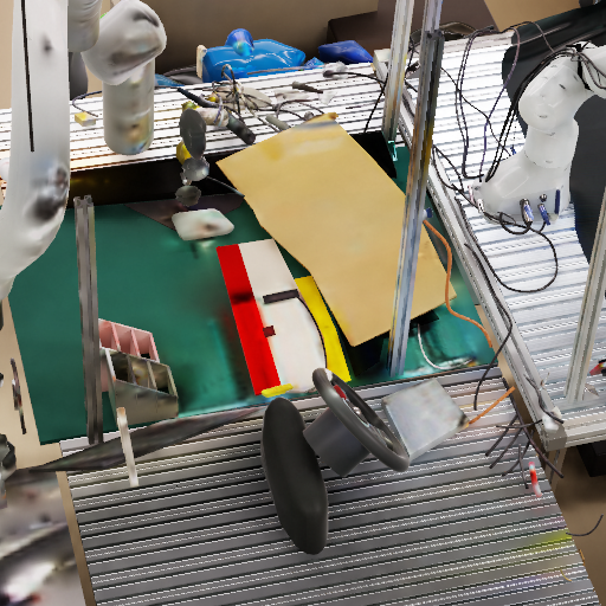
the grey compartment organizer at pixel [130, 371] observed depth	3.76 m
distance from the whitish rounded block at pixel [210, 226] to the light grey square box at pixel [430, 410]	0.67 m
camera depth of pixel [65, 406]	3.84 m
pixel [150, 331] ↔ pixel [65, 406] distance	0.26 m
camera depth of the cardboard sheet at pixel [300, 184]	4.23 m
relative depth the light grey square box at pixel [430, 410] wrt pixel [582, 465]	-0.83 m
